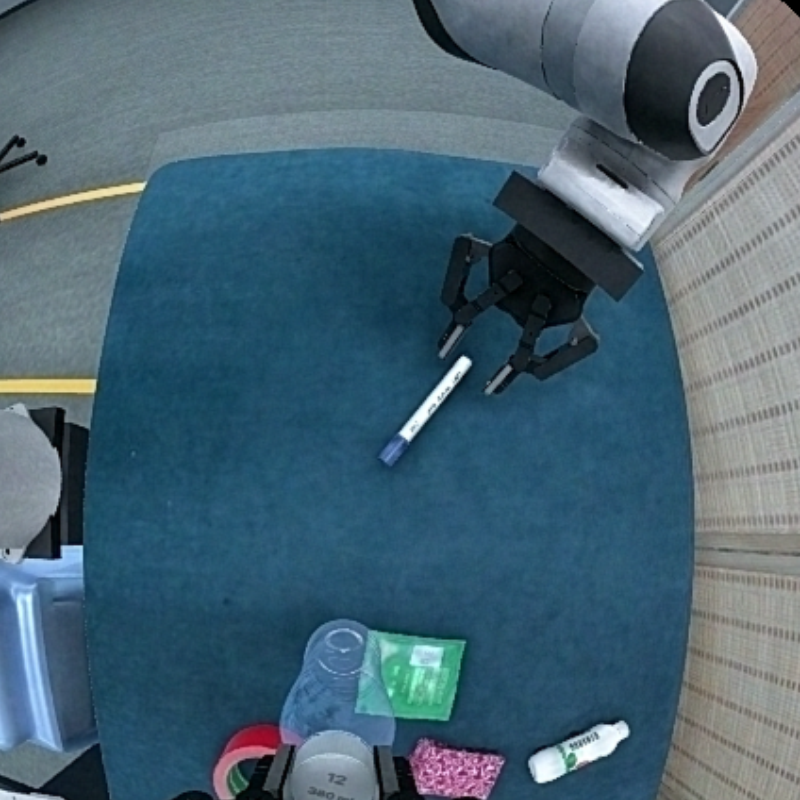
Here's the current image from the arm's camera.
The left/right gap between the gripper fingers and the small white bottle at column 587, row 742 measures 25.8 cm to the right.
Lining up the fingers on the clear bottle at column 340, row 666 means moving them 0.1 cm to the right and 2.8 cm up.
The camera sees the clear bottle at column 340, row 666 at a depth of 20.2 cm.
